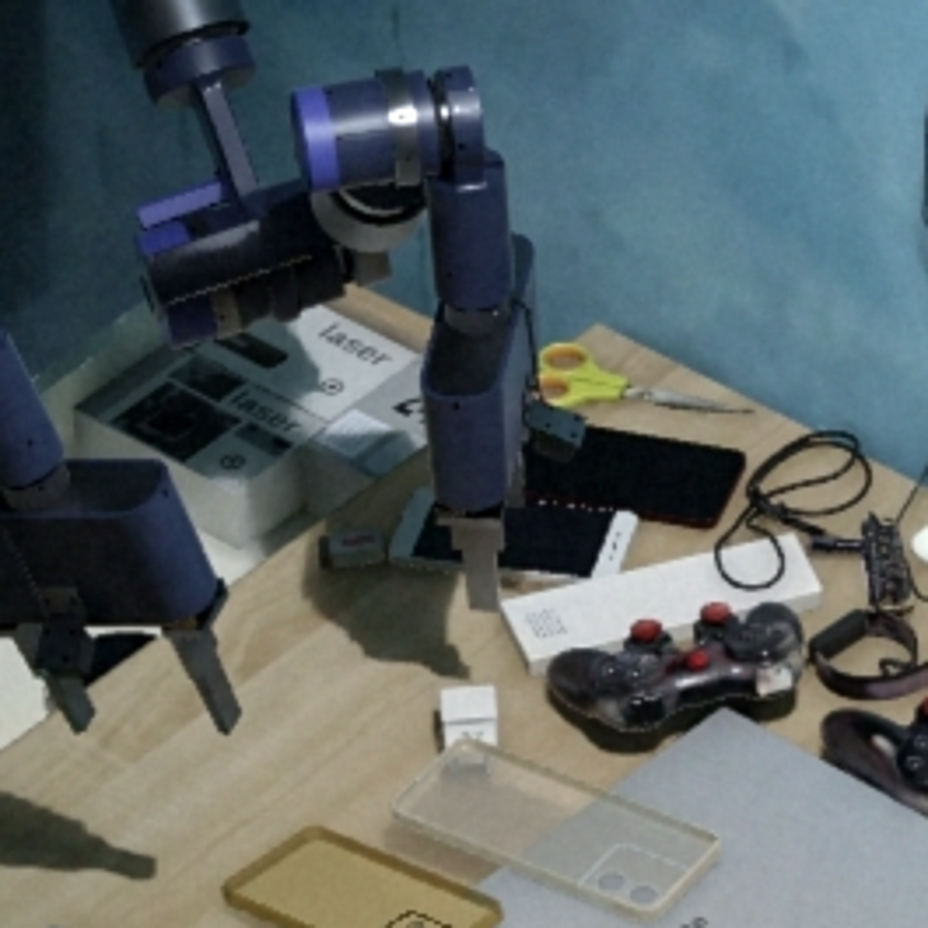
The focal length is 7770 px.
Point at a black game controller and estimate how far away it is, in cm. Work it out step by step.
Pixel: (765, 660)
Opposite edges: (557, 696), (804, 635)
Span in the image = sqrt((804 - 557)^2 + (696 - 635)^2) = 254 px
Real span: about 15.1 cm
Distance = focal length * real span / span in the image = 7770 * 15.1 / 254 = 461.9 cm
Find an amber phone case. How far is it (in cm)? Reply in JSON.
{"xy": [334, 877], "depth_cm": 450.2}
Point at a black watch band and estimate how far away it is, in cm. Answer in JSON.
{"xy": [908, 684], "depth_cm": 461.7}
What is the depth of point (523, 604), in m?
4.677
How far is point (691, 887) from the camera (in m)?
4.466
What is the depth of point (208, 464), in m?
4.886
